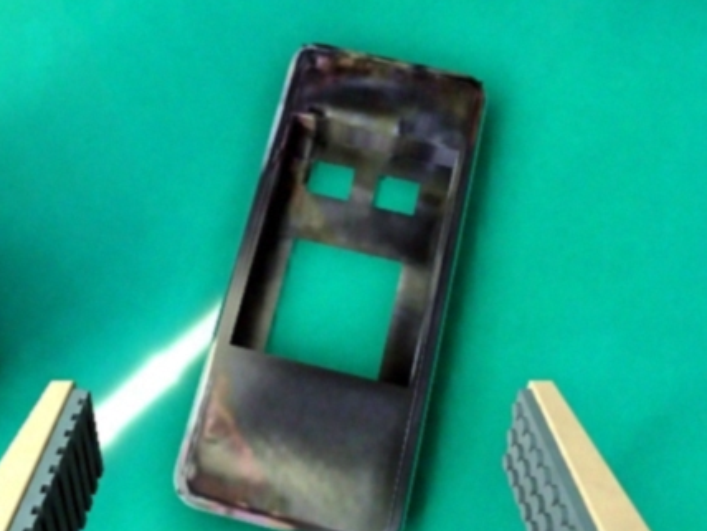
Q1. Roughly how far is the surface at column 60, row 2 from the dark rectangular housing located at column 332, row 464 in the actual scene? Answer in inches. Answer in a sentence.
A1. The distance of the surface at column 60, row 2 from the dark rectangular housing located at column 332, row 464 is about 6.4 inches.

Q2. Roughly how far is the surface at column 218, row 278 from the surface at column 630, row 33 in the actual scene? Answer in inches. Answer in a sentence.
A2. The distance of the surface at column 218, row 278 from the surface at column 630, row 33 is about 5.7 inches.

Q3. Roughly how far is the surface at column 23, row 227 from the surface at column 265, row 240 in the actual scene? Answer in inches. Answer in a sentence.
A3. The distance of the surface at column 23, row 227 from the surface at column 265, row 240 is about 2.7 inches.

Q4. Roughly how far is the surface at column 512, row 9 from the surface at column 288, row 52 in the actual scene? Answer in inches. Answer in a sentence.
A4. The distance of the surface at column 512, row 9 from the surface at column 288, row 52 is about 2.8 inches.

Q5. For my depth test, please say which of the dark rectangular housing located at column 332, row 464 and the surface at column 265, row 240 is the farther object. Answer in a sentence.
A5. Checking the dark rectangular housing located at column 332, row 464 against the surface at column 265, row 240, the farther from the camera turns out to be the surface at column 265, row 240.

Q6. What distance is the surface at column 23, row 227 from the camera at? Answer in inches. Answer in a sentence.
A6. The surface at column 23, row 227 appears at a camera distance of 7.7 inches.

